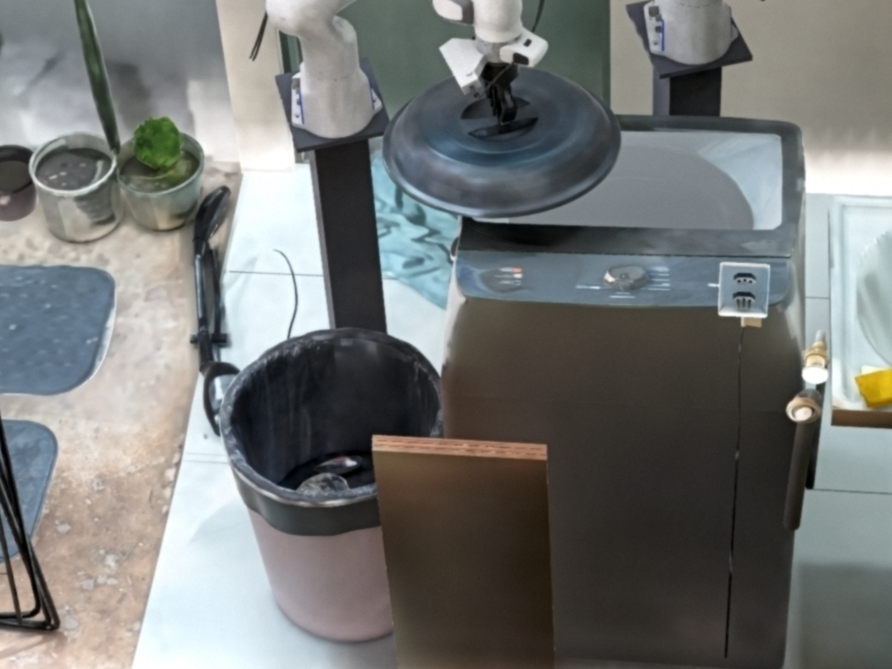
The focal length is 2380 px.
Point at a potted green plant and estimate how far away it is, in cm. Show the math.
Pixel: (158, 144)
Endpoints: (150, 230), (167, 117)
Span in pixels = √((167 - 150)² + (230 - 117)²) = 114 px
Physical span ≈ 30.1 cm
Distance from the camera = focal length · physical span / span in pixels = 2380 · 30.1 / 114 = 628.4 cm
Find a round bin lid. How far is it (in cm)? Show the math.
Pixel: (560, 158)
Endpoints: (382, 158), (620, 128)
Span in pixels = √((620 - 382)² + (158 - 128)²) = 240 px
Physical span ≈ 45.4 cm
Distance from the camera = focal length · physical span / span in pixels = 2380 · 45.4 / 240 = 450.2 cm
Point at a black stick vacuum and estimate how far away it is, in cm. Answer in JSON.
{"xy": [212, 210], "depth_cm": 600.7}
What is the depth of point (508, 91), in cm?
441.9
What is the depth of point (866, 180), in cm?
589.9
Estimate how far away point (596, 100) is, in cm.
459.6
